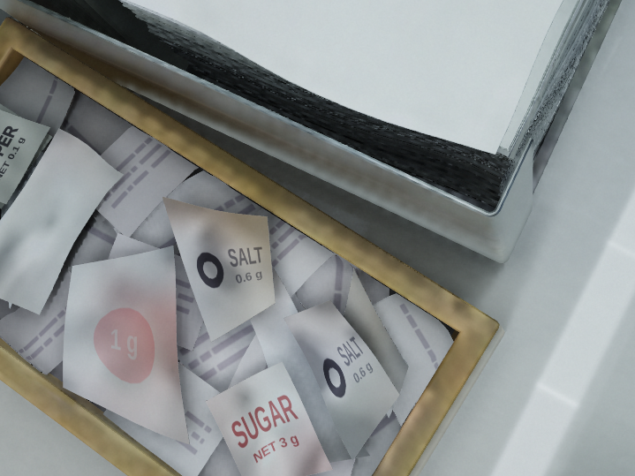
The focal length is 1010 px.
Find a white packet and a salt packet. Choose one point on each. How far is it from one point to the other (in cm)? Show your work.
White packet: pixel (59, 208), depth ≈ 29.5 cm
Salt packet: pixel (351, 367), depth ≈ 27.0 cm
Offset across the image ≈ 9.4 cm
Depth offset = 29.5 - 27.0 = 2.5 cm
Total distance = √(offset across the image² + depth offset²) = √(9.4² + 2.5²) = 9.7 cm
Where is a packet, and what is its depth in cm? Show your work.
Pixel: (138, 307)
Edge pixels: (113, 258), (126, 418)
Size in the image = √((126 - 113)² + (418 - 258)²) = 161 px
Real size ≈ 4.4 cm
Depth = focal length × real size / size in the image = 1010 × 4.4 / 161 = 27.6 cm
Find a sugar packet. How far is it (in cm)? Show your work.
Pixel: (256, 421)
Edge pixels: (230, 452), (307, 415)
Size in the image = √((307 - 230)² + (452 - 415)²) = 85 px
Real size ≈ 2.3 cm
Depth = focal length × real size / size in the image = 1010 × 2.3 / 85 = 27.3 cm
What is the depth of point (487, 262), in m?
0.33
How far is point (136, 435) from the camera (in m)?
0.28
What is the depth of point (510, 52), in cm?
24.1
